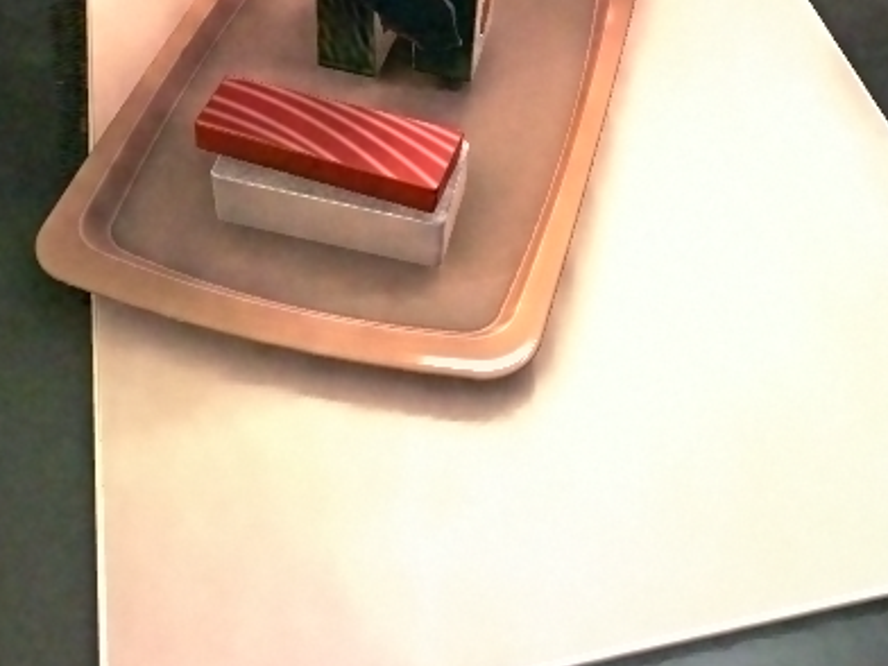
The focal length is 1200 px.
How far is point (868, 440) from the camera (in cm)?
34.2
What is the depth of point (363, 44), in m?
0.407
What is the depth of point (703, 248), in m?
0.385
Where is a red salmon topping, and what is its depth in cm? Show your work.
Location: (325, 137)
Opposite edges: (202, 112), (453, 173)
Apparent size = sqrt((453 - 202)^2 + (173 - 112)^2) = 258 px
True size: about 7.7 cm
Depth = focal length * true size / apparent size = 1200 * 7.7 / 258 = 35.8 cm
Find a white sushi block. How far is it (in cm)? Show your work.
Location: (354, 211)
Opposite edges: (217, 216), (459, 203)
Apparent size = sqrt((459 - 217)^2 + (216 - 203)^2) = 242 px
True size: about 7.4 cm
Depth = focal length * true size / apparent size = 1200 * 7.4 / 242 = 36.7 cm
